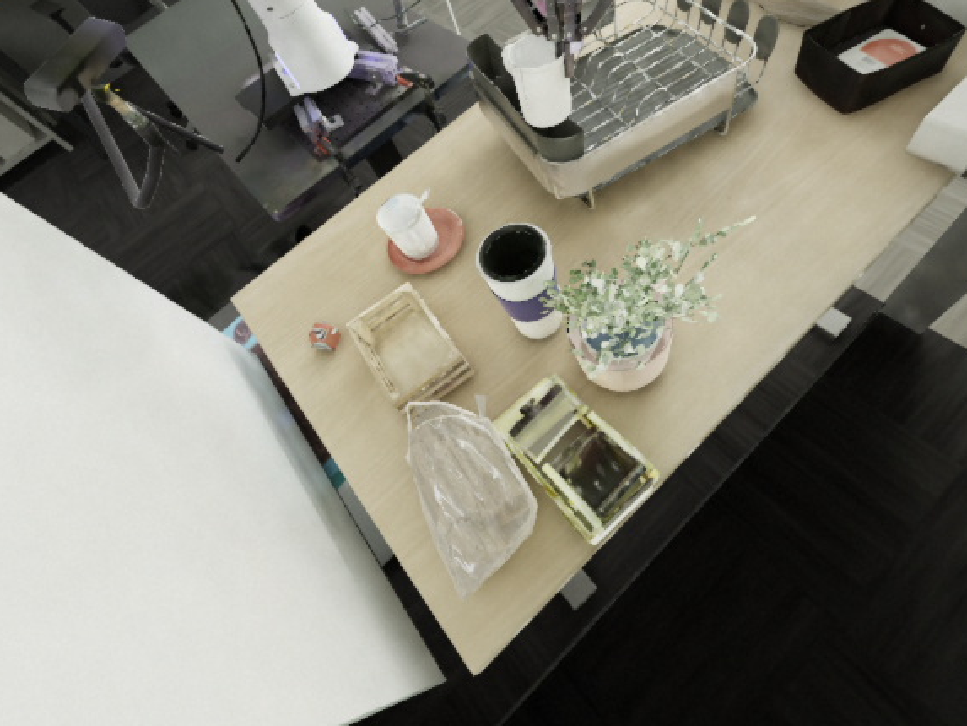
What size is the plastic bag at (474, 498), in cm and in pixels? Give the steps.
Real span ≈ 19.4 cm
Edge pixels: (429, 401), (504, 563)
Apparent span = √((504 − 429)² + (563 − 401)²) = 179 px
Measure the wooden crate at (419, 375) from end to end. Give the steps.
Real span ≈ 16.9 cm
Edge pixels: (373, 305), (439, 398)
Apparent span = √((439 − 373)² + (398 − 305)²) = 114 px
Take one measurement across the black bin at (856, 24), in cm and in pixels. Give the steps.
Real span ≈ 15.3 cm
Edge pixels: (858, 4), (900, 91)
Apparent span = √((900 − 858)² + (91 − 4)²) = 97 px
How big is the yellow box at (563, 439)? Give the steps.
Real span ≈ 17.6 cm
Edge pixels: (525, 395), (627, 513)
Apparent span = √((627 − 525)² + (513 − 395)²) = 156 px
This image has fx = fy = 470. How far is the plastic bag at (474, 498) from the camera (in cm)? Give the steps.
Depth = focal length × real span ÷ apparent span = 470 × 19.4 ÷ 179 = 50.9 cm
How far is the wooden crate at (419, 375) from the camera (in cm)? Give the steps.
Depth = focal length × real span ÷ apparent span = 470 × 16.9 ÷ 114 = 69.7 cm
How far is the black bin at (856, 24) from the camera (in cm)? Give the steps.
Depth = focal length × real span ÷ apparent span = 470 × 15.3 ÷ 97 = 74.1 cm
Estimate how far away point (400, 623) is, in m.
0.66
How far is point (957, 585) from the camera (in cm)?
105.8
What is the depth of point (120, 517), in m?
0.38
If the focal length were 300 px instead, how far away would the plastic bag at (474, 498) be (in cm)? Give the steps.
Depth = focal length × real span ÷ apparent span = 300 × 19.4 ÷ 179 = 32.5 cm
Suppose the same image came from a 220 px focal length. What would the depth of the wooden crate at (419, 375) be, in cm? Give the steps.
Depth = focal length × real span ÷ apparent span = 220 × 16.9 ÷ 114 = 32.6 cm
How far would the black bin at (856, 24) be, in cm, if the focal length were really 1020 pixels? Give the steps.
Depth = focal length × real span ÷ apparent span = 1020 × 15.3 ÷ 97 = 160.9 cm
